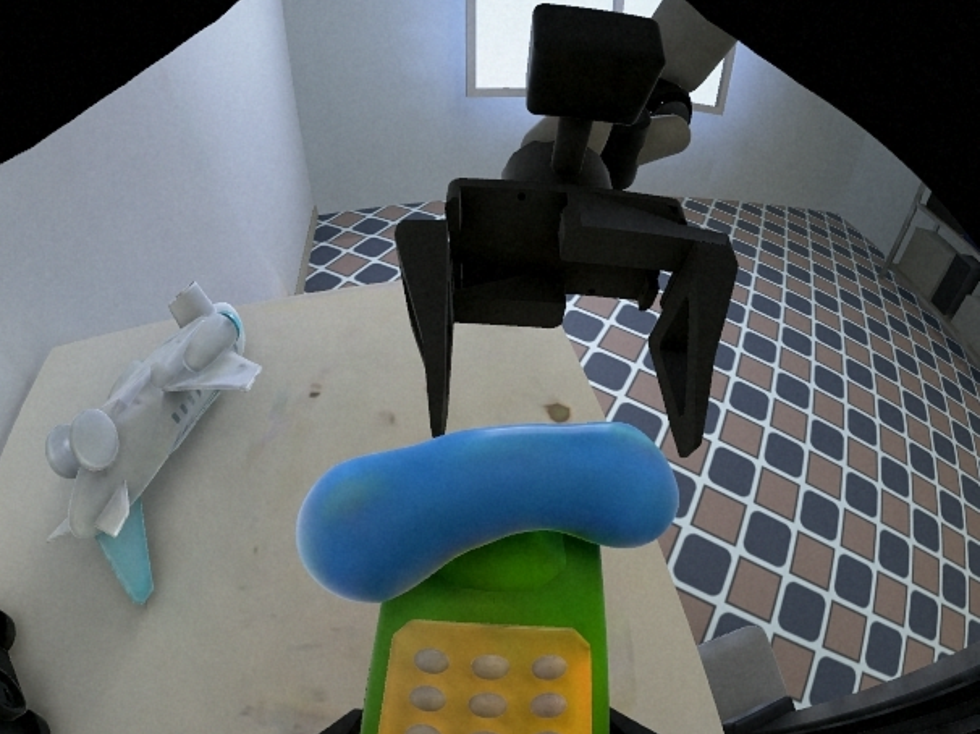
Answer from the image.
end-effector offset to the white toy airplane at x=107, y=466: 19.5 centimeters left, 4.1 centimeters up, 10.7 centimeters forward.
